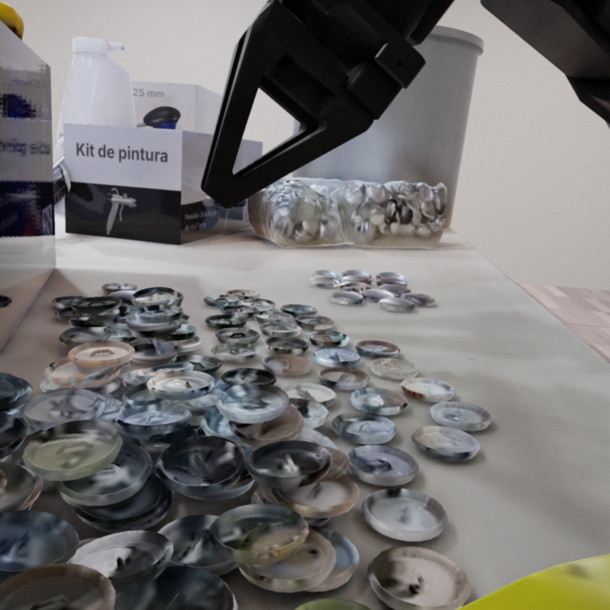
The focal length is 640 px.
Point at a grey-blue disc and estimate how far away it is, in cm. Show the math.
Pixel: (370, 433)
Edge pixels: (333, 428), (396, 428)
Size in pixels = 396 - 333 = 63 px
True size ≈ 2.0 cm
Depth = focal length × true size / size in pixels = 640 × 2.0 / 63 = 20.3 cm
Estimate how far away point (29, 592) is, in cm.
10.5
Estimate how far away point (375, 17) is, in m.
0.262
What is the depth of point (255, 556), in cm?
12.2
